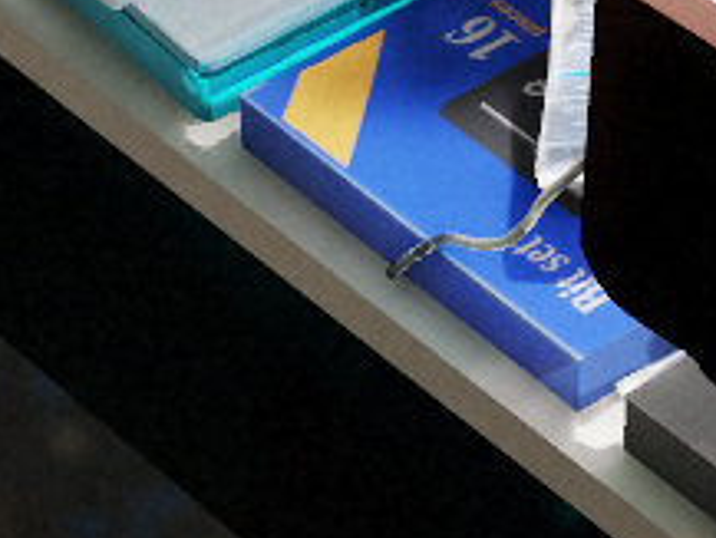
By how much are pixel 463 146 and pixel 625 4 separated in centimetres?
25.4

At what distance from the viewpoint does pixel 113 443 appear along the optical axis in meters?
2.687

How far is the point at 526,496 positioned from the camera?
85.76 inches

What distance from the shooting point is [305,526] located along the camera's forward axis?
2353mm

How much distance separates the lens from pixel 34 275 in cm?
245.8

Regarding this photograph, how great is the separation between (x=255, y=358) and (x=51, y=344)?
19.1cm

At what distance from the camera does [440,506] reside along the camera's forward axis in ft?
7.357

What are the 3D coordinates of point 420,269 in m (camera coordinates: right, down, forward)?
(0.024, 0.000, 2.009)

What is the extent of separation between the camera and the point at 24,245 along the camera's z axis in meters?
2.452

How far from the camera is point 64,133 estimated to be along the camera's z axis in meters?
2.365

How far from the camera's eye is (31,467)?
8.696ft

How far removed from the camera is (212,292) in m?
2.320

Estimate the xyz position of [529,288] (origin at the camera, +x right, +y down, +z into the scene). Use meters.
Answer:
(0.066, 0.008, 1.974)

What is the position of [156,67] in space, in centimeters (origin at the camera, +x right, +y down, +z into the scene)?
(-8.2, -8.2, 210.6)

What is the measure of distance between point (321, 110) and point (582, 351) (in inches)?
6.88
